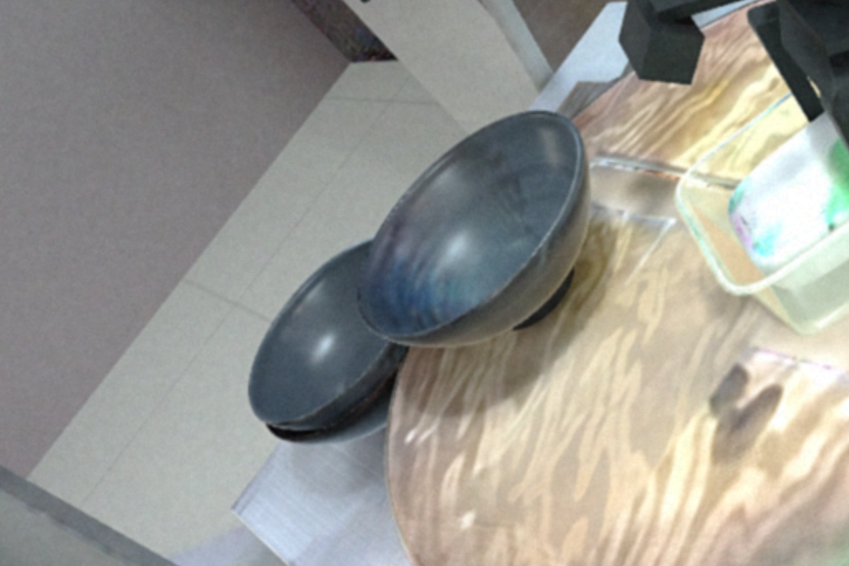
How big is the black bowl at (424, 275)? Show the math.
Actual size ≈ 16.3 cm
Edge pixels: (389, 340), (583, 145)
Size in the image = √((583 - 389)² + (340 - 145)²) = 275 px
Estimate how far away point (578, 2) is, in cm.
168.1
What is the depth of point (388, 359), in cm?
78.9
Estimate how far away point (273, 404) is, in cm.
87.5
